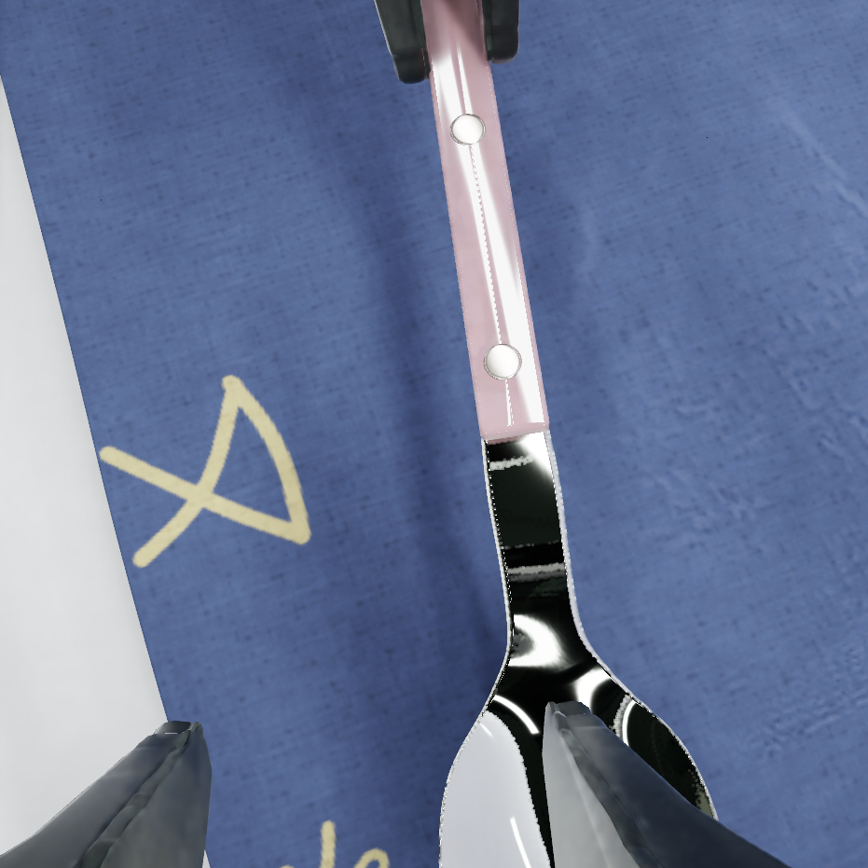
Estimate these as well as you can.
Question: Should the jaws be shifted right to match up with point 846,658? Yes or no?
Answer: Yes.

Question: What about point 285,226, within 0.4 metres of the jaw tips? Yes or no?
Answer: Yes.

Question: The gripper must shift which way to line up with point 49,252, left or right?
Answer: Left.

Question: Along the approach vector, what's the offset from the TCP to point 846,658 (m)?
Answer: Approximately 0.07 metres.

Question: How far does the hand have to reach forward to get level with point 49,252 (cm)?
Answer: Approximately 17 centimetres.

